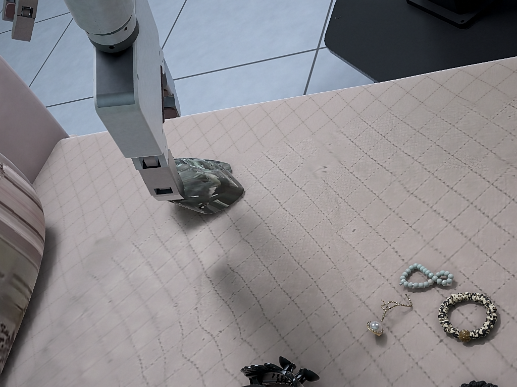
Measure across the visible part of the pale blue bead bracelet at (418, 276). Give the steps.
Actual size ≈ 5.3 cm
Edges: (402, 272), (447, 284)
Apparent size = √((447 - 402)² + (284 - 272)²) = 47 px
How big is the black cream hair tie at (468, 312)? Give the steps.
Actual size ≈ 5.5 cm
Edges: (454, 337), (480, 293)
Apparent size = √((480 - 454)² + (337 - 293)²) = 51 px
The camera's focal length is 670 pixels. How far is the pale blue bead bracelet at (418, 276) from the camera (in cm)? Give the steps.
Depth = focal length · actual size / apparent size = 670 · 5.3 / 47 = 75.6 cm
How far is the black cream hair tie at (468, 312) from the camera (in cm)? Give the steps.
Depth = focal length · actual size / apparent size = 670 · 5.5 / 51 = 72.3 cm
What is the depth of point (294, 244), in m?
0.869
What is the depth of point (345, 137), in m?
0.951
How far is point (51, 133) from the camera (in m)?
1.300
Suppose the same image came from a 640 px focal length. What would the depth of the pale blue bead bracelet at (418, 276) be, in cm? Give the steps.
Depth = focal length · actual size / apparent size = 640 · 5.3 / 47 = 72.2 cm
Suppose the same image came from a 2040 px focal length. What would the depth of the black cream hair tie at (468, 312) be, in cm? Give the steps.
Depth = focal length · actual size / apparent size = 2040 · 5.5 / 51 = 220.0 cm
